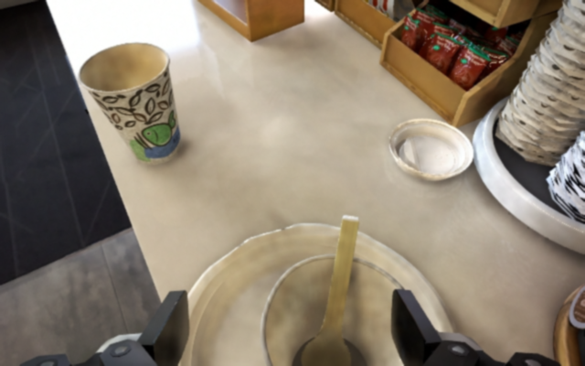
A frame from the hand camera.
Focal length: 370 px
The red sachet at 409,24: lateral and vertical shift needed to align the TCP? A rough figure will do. Right 16 cm, up 19 cm.
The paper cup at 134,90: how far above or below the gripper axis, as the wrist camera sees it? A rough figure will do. Up 10 cm.
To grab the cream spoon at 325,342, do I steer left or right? Right.
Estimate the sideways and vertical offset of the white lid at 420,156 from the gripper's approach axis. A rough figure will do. Right 15 cm, up 3 cm.
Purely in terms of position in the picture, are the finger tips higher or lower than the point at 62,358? Higher.
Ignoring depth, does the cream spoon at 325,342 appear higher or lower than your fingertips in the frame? Lower.
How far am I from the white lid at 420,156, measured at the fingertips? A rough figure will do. 32 cm.
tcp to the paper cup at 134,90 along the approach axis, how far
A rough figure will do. 20 cm.
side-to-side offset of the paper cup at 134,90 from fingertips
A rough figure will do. Left 15 cm.
